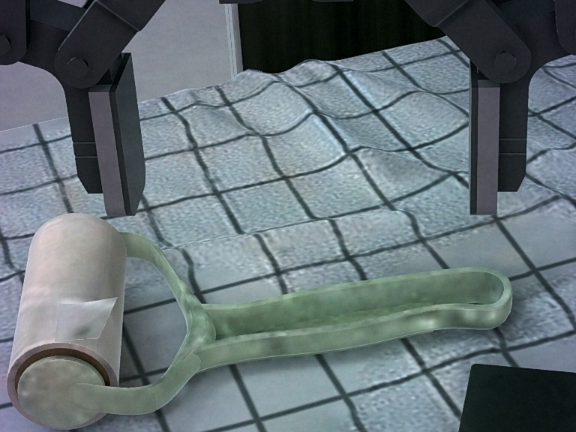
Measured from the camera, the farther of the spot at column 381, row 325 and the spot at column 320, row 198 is the spot at column 320, row 198.
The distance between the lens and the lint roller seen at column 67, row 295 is 59 cm.
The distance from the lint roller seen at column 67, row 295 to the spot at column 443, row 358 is 16 cm.
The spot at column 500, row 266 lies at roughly 68 cm from the camera.
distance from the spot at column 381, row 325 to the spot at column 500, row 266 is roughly 9 cm
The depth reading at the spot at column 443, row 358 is 62 cm.
